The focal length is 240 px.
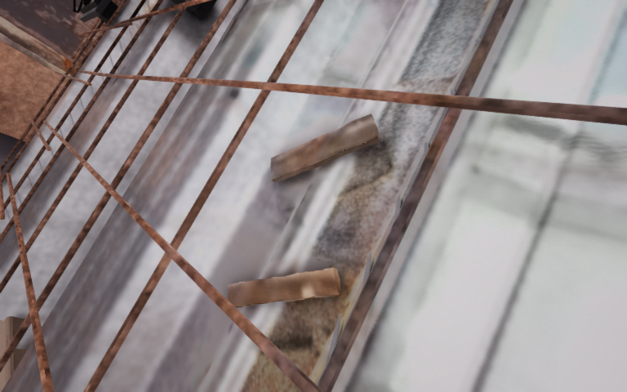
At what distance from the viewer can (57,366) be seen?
235mm

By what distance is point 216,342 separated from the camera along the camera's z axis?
0.228 meters

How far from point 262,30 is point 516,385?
1.137 ft

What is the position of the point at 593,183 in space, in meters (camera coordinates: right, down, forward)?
(0.119, -0.005, 0.104)

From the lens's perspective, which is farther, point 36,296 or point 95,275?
point 36,296

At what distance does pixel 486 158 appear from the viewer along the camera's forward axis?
0.125 metres

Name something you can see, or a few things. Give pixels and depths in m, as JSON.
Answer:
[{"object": "brown wood offcut", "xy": [362, 135], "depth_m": 0.209}, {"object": "brown wooden strip", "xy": [319, 286], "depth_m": 0.181}]

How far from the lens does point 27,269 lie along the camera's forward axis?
30.4 centimetres

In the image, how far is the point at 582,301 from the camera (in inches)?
3.68

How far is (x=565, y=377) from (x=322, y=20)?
339 millimetres

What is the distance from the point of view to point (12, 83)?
0.740m

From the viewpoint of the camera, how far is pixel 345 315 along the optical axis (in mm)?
166

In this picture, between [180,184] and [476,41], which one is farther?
[180,184]

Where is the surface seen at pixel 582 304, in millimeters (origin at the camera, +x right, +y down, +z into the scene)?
(103, 41, 93)

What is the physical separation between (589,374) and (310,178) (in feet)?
0.666

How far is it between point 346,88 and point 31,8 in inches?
47.43

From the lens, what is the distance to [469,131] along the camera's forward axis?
5.22 inches

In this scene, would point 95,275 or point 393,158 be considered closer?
point 393,158
